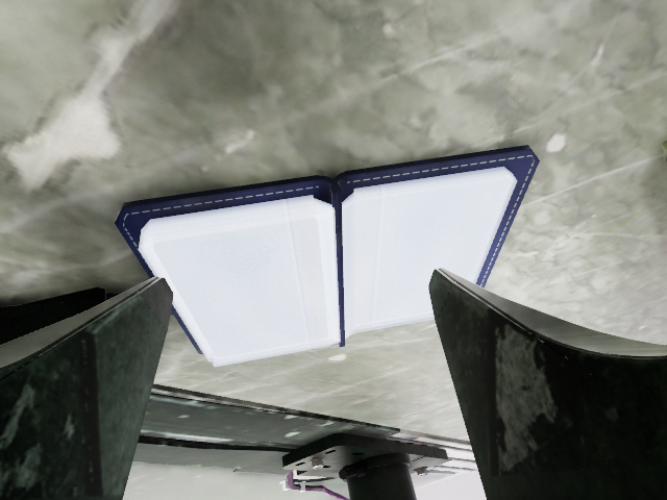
> Gripper needs to go left or right to reach the dark blue card holder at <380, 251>?
The answer is right.
> Sideways move to line up with pixel <315, 119>, please.
Close to 8 mm to the right.
> Sideways move to line up with pixel <349, 409>, please.
25 mm to the right, approximately.
> Give me the fingertip distance to pixel <627, 100>.
Pixel <627, 100> is 119 mm away.
> How far must I push the gripper forward so the fingertips line up with the dark blue card holder?
Looks like 16 mm.
